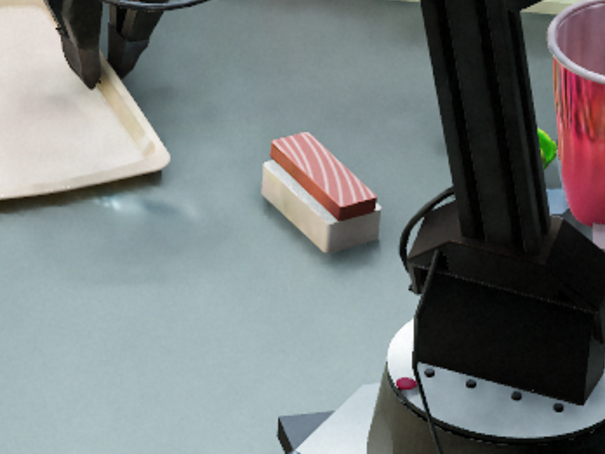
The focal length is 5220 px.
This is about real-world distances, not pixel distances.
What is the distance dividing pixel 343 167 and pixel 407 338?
0.921 feet

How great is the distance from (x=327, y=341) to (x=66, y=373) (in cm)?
14.4

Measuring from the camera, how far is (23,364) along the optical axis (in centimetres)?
276.3

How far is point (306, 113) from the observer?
299.0 cm

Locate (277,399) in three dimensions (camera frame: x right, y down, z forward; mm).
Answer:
(-13, 91, 2751)

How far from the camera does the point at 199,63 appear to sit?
9.937 feet

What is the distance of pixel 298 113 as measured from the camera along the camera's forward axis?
2989 millimetres

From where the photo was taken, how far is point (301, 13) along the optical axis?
3.083 metres

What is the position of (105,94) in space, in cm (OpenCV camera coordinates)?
(-11.3, -7.5, 298.5)

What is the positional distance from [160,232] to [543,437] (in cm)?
39.1

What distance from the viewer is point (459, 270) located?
254.8cm

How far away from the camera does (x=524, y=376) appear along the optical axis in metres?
2.583

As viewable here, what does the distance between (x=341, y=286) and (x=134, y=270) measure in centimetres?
11.3

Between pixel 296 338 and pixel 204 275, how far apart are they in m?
0.075

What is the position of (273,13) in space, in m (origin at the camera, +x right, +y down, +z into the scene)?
(-0.017, -0.126, 3.081)

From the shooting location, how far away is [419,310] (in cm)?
252.9

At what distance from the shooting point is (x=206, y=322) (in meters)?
2.806
